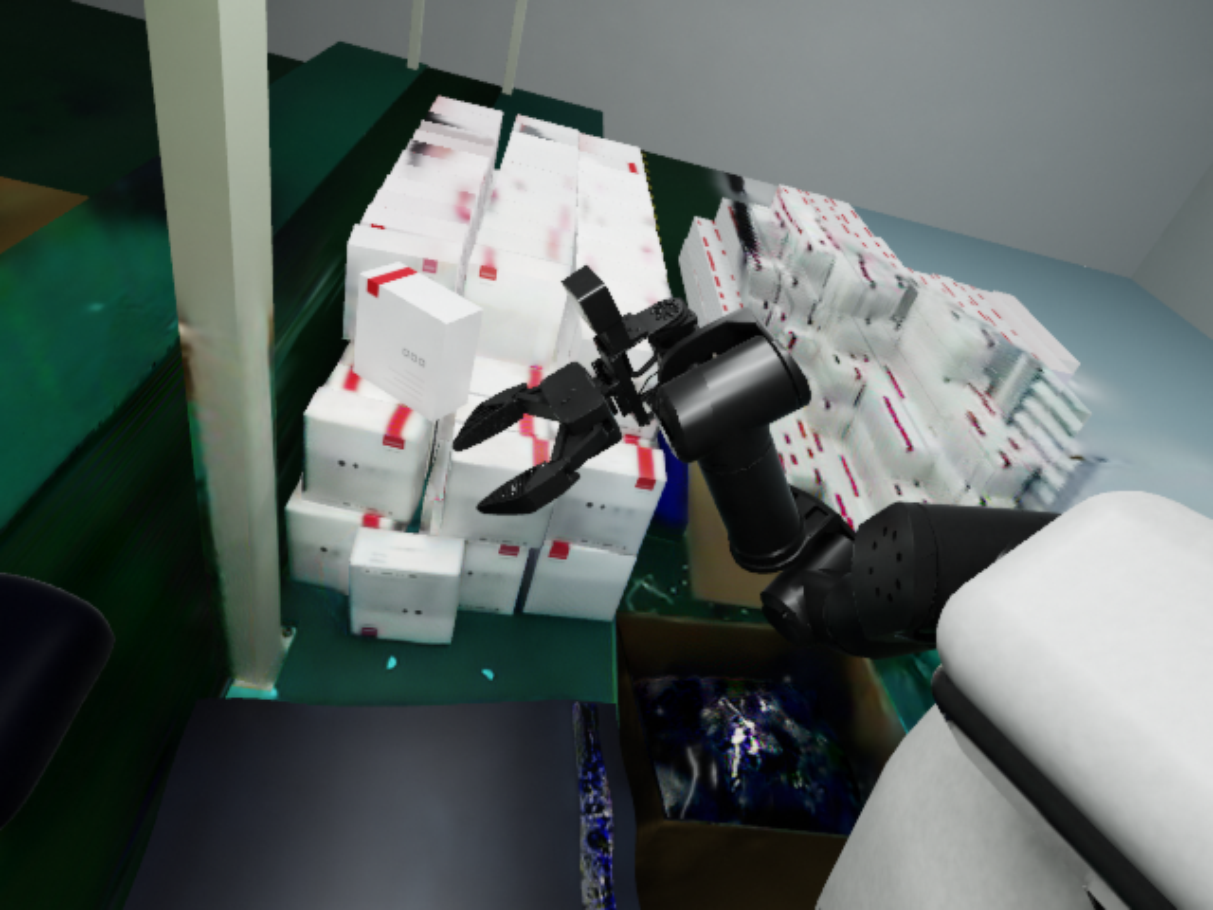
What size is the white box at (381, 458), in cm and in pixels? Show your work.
Actual span ≈ 14.2 cm
Endpoints: (303, 441), (426, 469)
Apparent span = √((426 − 303)² + (469 − 441)²) = 126 px
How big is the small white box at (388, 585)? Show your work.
Actual span ≈ 12.9 cm
Endpoints: (348, 580), (460, 594)
Apparent span = √((460 − 348)² + (594 − 580)²) = 113 px
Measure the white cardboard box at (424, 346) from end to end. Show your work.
Actual span ≈ 14.8 cm
Endpoints: (358, 309), (471, 373)
Apparent span = √((471 − 358)² + (373 − 309)²) = 130 px
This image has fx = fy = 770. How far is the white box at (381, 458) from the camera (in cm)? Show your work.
Depth = focal length × actual span ÷ apparent span = 770 × 14.2 ÷ 126 = 86.8 cm
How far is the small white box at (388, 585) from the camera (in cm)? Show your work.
Depth = focal length × actual span ÷ apparent span = 770 × 12.9 ÷ 113 = 87.9 cm
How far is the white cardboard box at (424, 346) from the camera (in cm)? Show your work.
Depth = focal length × actual span ÷ apparent span = 770 × 14.8 ÷ 130 = 87.7 cm
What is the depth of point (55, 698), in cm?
73.7
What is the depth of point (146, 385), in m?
1.240
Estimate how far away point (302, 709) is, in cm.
85.1
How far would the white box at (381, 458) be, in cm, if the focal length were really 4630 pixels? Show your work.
Depth = focal length × actual span ÷ apparent span = 4630 × 14.2 ÷ 126 = 521.8 cm
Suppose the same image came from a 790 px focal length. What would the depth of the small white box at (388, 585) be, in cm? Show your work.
Depth = focal length × actual span ÷ apparent span = 790 × 12.9 ÷ 113 = 90.2 cm
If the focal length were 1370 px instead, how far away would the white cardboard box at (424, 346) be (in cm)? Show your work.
Depth = focal length × actual span ÷ apparent span = 1370 × 14.8 ÷ 130 = 156.0 cm
